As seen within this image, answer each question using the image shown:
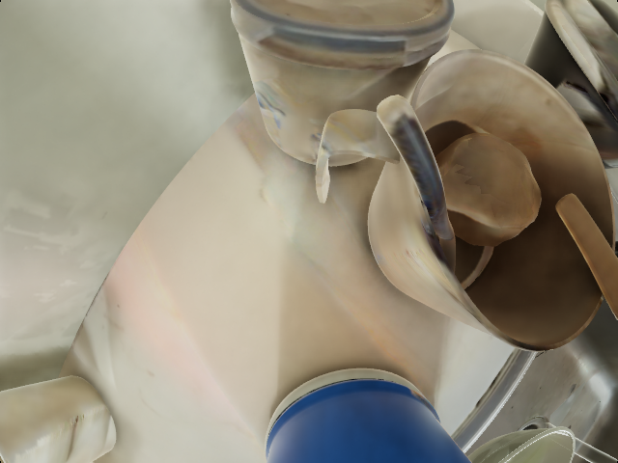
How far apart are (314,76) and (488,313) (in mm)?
132

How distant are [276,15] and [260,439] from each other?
0.23 m

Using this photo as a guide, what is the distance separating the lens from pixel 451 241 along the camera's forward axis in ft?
0.34

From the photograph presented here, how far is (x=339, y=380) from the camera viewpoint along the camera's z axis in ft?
0.46

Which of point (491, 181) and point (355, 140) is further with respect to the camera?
point (491, 181)

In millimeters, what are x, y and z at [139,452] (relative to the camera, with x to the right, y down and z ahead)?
(-151, 197, 142)

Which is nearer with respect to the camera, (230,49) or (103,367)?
(230,49)

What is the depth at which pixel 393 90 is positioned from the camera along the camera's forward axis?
98 millimetres

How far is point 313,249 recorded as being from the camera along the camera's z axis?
0.17 meters

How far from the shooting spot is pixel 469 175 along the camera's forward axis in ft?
0.34

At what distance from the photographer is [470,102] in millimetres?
106

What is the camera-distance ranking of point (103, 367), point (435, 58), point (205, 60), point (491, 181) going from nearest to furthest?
point (491, 181), point (205, 60), point (103, 367), point (435, 58)

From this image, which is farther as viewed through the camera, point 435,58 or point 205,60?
point 435,58

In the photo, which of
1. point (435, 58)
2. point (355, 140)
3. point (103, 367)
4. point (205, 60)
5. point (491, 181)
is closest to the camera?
point (355, 140)

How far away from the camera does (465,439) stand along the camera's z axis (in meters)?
0.14

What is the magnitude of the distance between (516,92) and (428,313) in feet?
0.47

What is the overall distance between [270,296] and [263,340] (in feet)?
0.10

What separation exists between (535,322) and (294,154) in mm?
161

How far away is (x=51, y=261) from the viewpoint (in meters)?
0.11

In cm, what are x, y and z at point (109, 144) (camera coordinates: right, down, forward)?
(-10.7, -4.7, 10.9)

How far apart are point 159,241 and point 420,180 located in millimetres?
179

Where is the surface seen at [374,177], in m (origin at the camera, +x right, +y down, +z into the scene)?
(0.044, -0.036, 0.174)

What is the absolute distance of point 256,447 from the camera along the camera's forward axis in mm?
145
